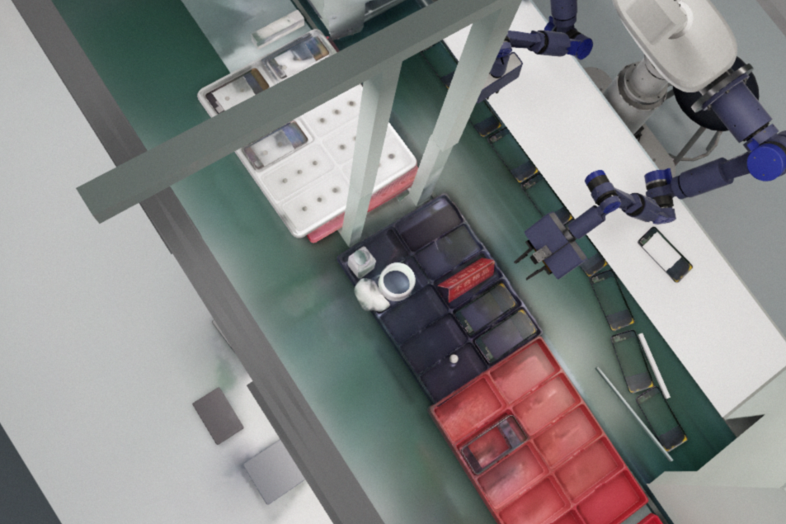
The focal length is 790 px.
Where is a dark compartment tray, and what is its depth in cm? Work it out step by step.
Position in the image: (448, 238)
Edge pixels: (392, 222), (487, 368)
Size in the image = sqrt((487 - 392)^2 + (368 - 222)^2) = 174 px
Real size: about 47.8 cm
Depth = focal length * real size / size in the image = 790 * 47.8 / 174 = 217.0 cm
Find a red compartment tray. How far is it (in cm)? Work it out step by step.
Position in the image: (521, 489)
Edge pixels: (481, 497), (598, 422)
Size in the image = sqrt((598 - 481)^2 + (497 - 422)^2) = 139 px
Real size: about 37.4 cm
Depth = focal length * real size / size in the image = 790 * 37.4 / 139 = 212.6 cm
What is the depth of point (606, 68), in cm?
335.2
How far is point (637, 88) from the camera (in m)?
2.344
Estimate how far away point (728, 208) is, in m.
3.260
